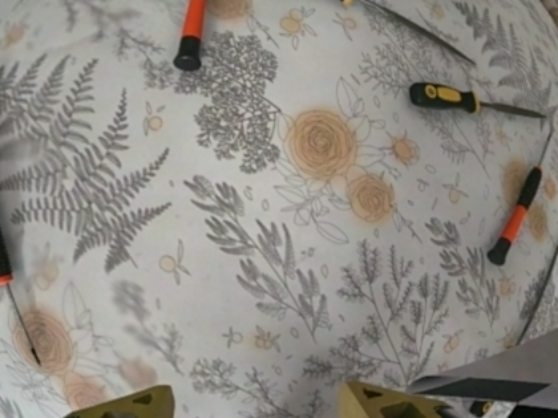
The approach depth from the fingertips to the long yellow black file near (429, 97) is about 4.4 inches.
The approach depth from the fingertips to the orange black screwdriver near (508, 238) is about 3.0 inches.
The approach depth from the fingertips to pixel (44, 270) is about 2.3 inches.
